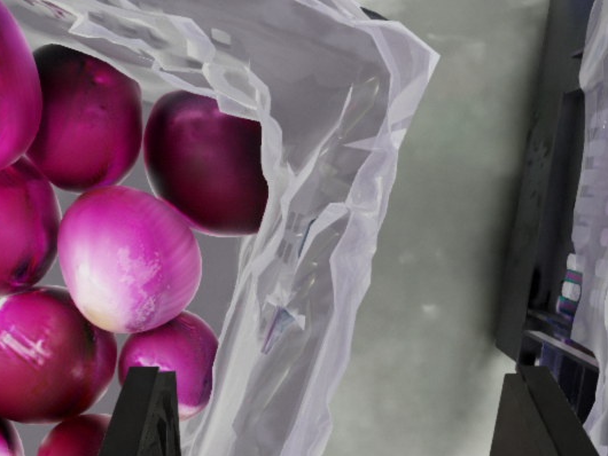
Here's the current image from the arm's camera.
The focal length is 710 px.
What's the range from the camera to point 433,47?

465 mm.

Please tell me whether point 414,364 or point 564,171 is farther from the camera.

Point 414,364.

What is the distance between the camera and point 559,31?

445 mm.

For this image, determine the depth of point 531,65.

472 mm.

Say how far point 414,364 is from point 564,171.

162 mm.

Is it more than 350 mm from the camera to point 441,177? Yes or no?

Yes.

